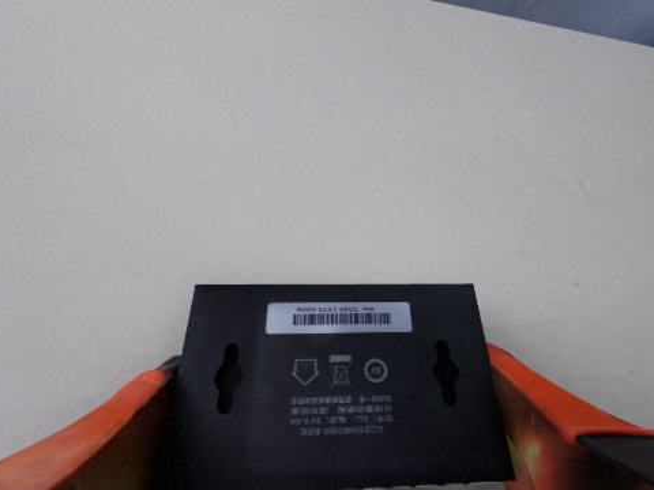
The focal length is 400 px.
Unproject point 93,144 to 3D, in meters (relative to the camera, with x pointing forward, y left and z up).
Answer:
(0.183, 0.100, 0.043)

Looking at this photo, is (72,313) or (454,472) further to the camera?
(72,313)

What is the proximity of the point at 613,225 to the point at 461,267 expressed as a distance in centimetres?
11.8

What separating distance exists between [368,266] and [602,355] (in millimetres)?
120

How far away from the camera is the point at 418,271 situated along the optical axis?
0.18 metres

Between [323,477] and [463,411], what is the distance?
3.8 cm

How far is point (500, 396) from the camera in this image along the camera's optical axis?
0.10 m

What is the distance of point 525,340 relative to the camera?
6.89 inches

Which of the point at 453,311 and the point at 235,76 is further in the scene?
the point at 235,76

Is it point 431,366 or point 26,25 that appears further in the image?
point 26,25

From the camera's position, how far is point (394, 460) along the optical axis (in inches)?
3.67

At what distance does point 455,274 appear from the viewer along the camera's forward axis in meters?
0.19

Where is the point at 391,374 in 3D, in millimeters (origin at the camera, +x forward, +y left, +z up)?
(104, -17, -34)

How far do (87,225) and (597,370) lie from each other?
0.745 ft

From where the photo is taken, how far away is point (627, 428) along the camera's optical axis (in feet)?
0.23

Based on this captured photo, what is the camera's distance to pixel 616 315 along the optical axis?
0.19m

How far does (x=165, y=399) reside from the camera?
3.90 inches
